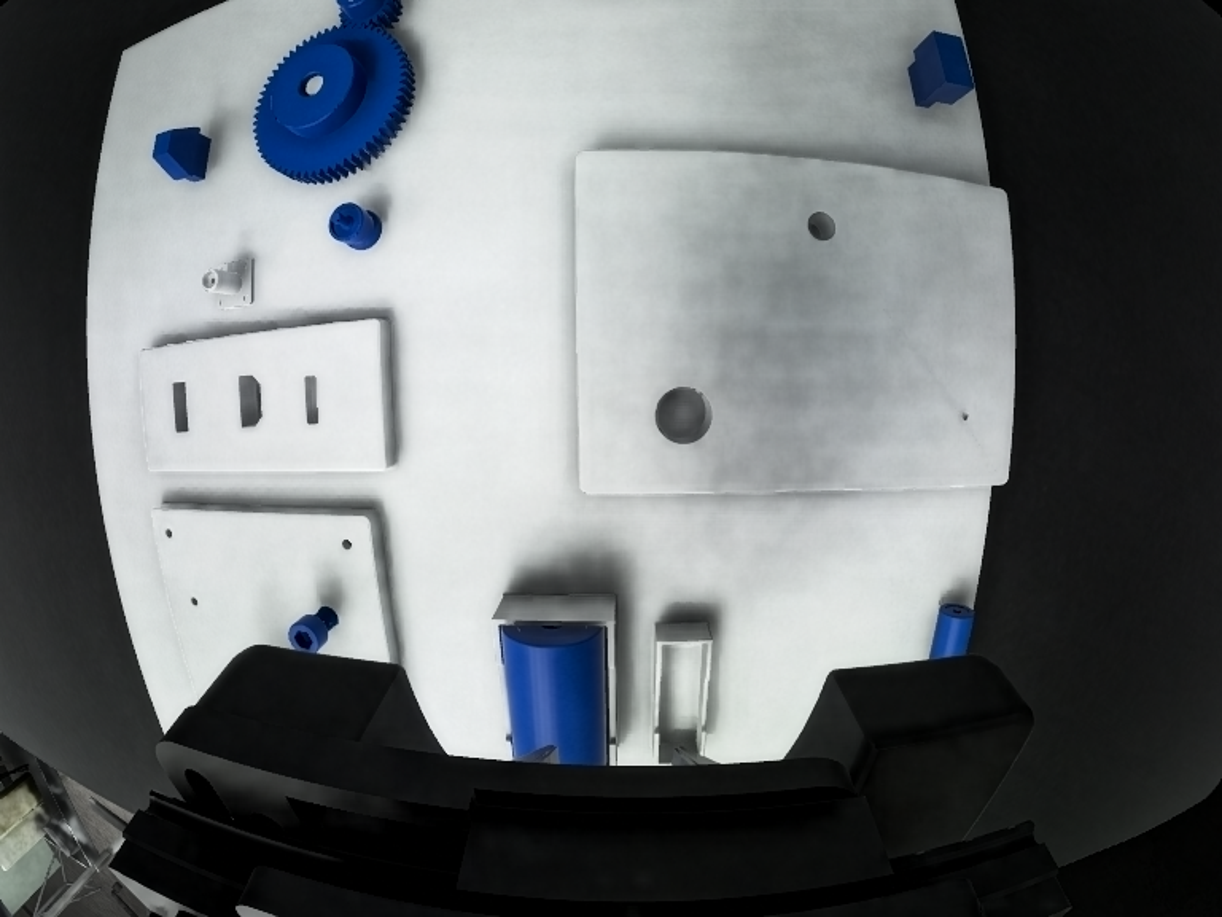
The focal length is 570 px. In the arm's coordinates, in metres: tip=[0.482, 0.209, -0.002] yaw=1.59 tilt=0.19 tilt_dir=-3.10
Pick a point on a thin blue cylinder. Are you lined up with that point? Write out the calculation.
Thin blue cylinder: at (960, 626)
Spot straight below the gripper: (617, 670)
Error right in the image ≈ 0.125 m
Error up in the image ≈ 0.018 m
Image right, in the arm's axes = (cos(yaw), sin(yaw)) = (cos(1.59), sin(1.59)) = (-0.019, 1.000)
Image up, in the arm's axes = (-sin(yaw), cos(yaw)) = (-1.000, -0.019)
Move = error right × image right + error up × image up = 0.125 × (-0.019, 1.000) + 0.018 × (-1.000, -0.019) = (-0.020, 0.125) m
New position = tip + move = (0.482, 0.209) + (-0.020, 0.125) = (0.462, 0.334) m
Length of the move = √((-0.020)² + 0.125²) = 0.127 m
Lined up (within 0.02 m)? 0.127 ≥ 0.02, so no
